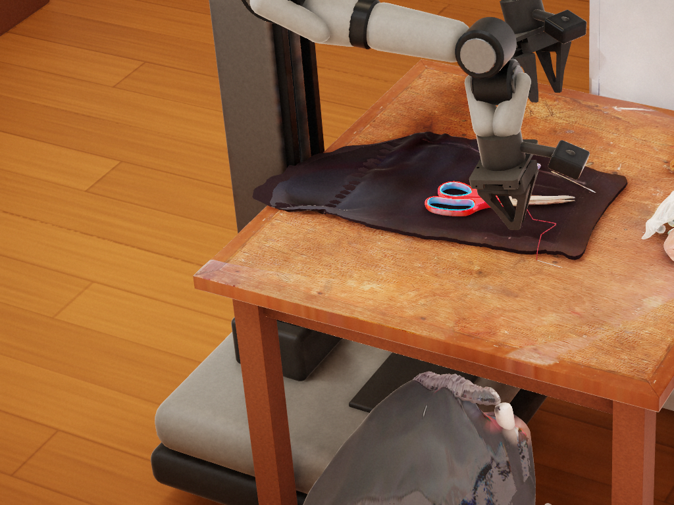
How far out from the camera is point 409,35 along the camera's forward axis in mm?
2287

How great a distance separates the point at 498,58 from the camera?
7.391ft

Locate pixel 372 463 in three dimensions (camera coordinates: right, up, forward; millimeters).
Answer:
(43, -255, 2206)

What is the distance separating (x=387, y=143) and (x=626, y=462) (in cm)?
65.5

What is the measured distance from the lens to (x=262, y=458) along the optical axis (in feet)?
8.682

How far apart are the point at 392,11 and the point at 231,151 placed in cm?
48.8

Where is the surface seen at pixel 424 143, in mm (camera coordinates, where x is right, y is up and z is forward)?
(129, 161, 2687)

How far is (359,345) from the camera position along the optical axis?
2.921 metres

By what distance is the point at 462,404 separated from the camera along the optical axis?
2223mm

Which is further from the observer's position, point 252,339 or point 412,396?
point 252,339

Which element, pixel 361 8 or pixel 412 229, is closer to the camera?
pixel 361 8

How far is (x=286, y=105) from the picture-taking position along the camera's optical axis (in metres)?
2.613

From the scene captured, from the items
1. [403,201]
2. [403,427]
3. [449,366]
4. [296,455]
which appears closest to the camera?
[403,427]

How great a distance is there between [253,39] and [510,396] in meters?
0.716

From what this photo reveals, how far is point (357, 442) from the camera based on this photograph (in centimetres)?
223.9

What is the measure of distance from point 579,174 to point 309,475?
68.6cm

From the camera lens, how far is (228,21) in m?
2.573
